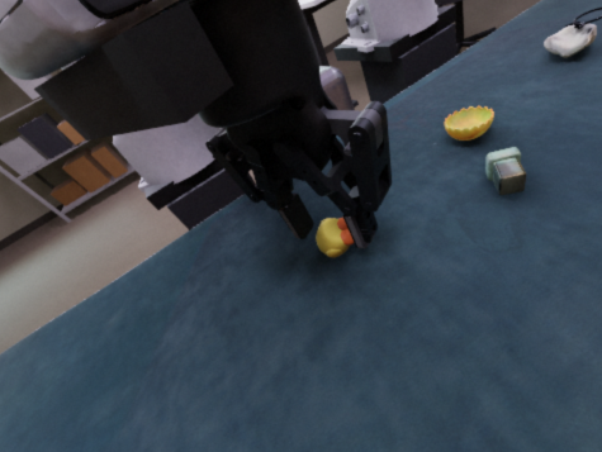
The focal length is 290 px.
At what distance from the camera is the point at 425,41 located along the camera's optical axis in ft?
1.894

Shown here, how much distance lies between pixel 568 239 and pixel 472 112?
7.04 inches

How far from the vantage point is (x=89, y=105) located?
13.0 cm

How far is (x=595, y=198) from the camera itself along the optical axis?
0.609 feet

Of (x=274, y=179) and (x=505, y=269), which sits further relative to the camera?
(x=274, y=179)

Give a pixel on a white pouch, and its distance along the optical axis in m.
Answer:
(582, 36), 0.305 m

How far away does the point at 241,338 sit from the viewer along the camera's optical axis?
0.233 meters

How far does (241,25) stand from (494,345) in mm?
201

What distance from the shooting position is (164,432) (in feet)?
0.666

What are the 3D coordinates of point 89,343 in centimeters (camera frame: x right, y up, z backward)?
(-21.3, -12.3, -31.6)

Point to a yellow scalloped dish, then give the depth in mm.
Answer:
(474, 118), 299 mm

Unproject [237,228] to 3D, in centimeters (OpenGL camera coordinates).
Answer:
(-7.2, -0.6, -35.9)

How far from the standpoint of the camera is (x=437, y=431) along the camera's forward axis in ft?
0.437

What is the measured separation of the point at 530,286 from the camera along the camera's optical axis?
0.163 meters

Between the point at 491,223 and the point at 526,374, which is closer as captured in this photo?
the point at 526,374

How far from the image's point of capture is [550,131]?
25.2 centimetres

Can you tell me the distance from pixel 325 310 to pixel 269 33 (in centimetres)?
17.2

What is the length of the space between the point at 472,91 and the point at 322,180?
0.303 meters

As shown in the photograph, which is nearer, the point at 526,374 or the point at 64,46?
the point at 64,46
